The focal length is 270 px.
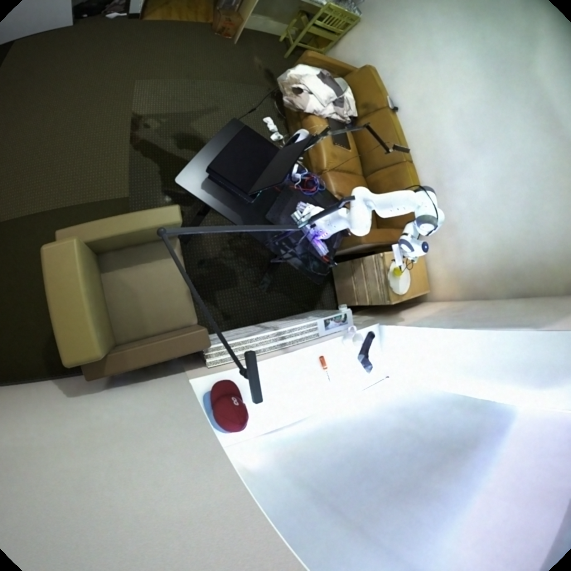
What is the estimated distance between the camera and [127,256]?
1.362m

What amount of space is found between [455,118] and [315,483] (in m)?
2.547

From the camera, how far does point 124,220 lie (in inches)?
45.02

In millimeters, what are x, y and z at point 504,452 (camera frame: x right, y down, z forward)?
(827, 629, 624)

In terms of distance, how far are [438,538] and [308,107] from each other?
279.2 centimetres

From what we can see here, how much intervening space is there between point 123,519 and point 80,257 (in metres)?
1.006

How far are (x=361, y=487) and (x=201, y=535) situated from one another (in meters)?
0.676

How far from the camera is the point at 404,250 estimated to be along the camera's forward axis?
57.62 inches

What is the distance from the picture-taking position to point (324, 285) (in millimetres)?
2479

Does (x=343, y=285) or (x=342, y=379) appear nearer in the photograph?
(x=342, y=379)

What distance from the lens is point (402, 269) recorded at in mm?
1951

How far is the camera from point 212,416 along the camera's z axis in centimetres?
113.4

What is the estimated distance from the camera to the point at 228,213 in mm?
1345

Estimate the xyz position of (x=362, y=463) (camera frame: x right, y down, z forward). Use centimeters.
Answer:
(30.6, 71.1, 87.4)

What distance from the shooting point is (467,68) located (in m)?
1.272

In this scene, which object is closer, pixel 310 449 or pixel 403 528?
pixel 403 528

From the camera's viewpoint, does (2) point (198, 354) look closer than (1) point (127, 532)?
No
